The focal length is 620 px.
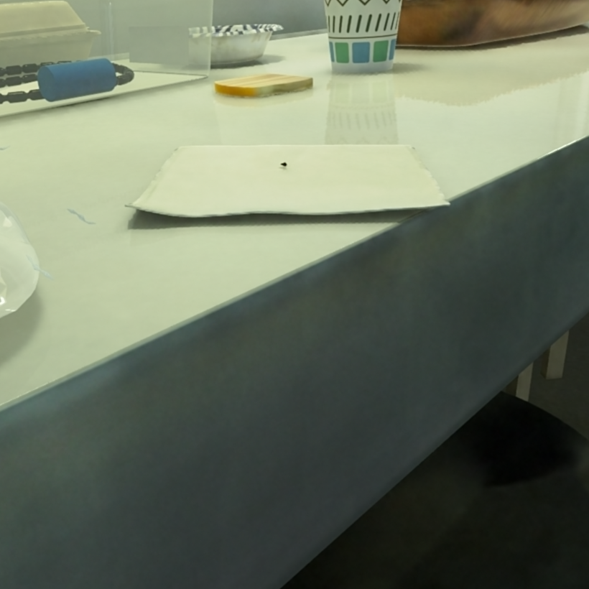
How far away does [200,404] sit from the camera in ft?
0.57

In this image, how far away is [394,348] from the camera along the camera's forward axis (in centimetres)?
24.5

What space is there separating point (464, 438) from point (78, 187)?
495mm

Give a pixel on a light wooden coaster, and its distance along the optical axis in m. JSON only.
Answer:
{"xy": [294, 82], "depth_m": 0.493}

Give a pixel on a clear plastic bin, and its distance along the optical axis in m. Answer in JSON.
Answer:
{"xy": [101, 34], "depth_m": 0.477}

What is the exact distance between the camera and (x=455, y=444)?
0.64m

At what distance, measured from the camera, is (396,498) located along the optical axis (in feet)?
1.90

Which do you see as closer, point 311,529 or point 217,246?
point 217,246

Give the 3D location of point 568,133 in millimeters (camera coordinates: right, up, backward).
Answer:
(143, 85, -332)

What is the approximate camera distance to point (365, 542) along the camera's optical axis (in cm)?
53.7

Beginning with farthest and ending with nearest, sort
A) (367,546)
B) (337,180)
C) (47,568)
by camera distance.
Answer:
1. (367,546)
2. (337,180)
3. (47,568)

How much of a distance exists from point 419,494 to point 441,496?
0.062 feet

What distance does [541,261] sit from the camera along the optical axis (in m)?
0.33

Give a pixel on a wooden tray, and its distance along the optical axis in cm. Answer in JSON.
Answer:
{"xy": [449, 21], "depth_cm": 71.5}

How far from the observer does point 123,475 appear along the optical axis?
0.533 feet

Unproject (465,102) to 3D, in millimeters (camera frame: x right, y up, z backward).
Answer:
(116, 132, -425)

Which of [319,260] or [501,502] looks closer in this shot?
[319,260]

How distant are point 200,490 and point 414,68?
1.683 ft

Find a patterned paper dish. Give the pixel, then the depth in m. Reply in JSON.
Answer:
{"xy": [256, 39], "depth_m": 0.683}

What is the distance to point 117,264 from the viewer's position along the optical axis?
19.6 cm

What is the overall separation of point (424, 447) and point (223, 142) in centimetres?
18.9
